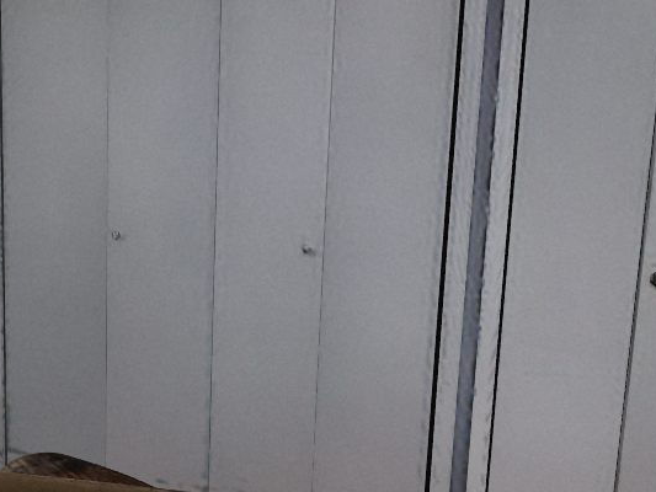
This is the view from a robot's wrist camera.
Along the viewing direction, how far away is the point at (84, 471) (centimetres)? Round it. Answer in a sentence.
Looking through the camera, the point at (84, 471) is about 62 centimetres away.
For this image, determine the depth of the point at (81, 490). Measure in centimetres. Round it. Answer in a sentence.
From where the picture was taken, the point at (81, 490) is about 39 centimetres away.
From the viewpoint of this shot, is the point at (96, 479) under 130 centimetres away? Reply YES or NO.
YES
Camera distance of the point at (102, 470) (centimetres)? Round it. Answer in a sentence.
The point at (102, 470) appears at a camera distance of 63 centimetres.
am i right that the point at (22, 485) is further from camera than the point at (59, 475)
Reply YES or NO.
NO
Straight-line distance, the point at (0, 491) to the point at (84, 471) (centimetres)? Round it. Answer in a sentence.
The vector from the point at (0, 491) to the point at (84, 471) has a length of 24 centimetres.
